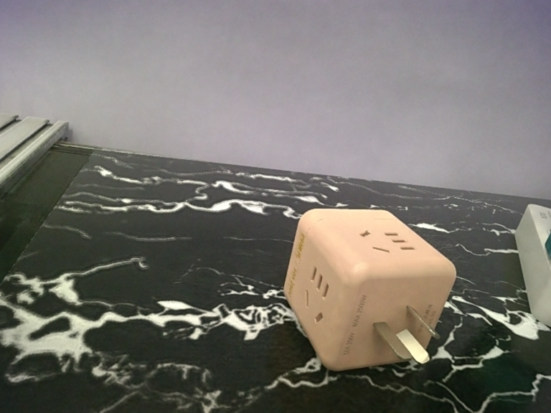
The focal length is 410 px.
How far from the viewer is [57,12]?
0.410 m

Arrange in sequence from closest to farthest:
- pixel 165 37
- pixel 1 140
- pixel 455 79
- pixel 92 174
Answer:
pixel 92 174 → pixel 1 140 → pixel 165 37 → pixel 455 79

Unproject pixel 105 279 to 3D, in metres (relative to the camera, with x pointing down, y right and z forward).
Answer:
(0.039, -0.090, 0.219)

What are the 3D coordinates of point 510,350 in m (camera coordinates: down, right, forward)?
(0.078, 0.128, 0.226)

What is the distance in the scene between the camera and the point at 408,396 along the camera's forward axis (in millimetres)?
182

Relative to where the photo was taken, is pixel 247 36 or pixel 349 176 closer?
pixel 247 36

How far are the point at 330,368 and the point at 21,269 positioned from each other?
16.4 centimetres

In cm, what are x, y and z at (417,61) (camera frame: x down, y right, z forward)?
(-17.4, 17.0, 49.4)

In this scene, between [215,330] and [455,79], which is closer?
[215,330]

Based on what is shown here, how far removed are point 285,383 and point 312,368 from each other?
17 mm

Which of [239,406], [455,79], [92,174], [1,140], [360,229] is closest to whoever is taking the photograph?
[239,406]

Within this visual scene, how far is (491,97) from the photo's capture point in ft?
1.741

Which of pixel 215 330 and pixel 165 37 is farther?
pixel 165 37

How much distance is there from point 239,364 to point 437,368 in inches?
3.83

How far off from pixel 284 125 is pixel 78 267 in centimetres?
32.8

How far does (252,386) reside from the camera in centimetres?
17.2

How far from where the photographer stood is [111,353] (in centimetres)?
17.5

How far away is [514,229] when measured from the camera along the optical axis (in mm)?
399

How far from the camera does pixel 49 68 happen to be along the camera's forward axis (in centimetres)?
43.0

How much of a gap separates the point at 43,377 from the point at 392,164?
0.477 metres

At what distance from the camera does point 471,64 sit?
0.507 metres

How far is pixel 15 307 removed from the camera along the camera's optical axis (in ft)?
0.620

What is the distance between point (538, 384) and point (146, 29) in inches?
17.36
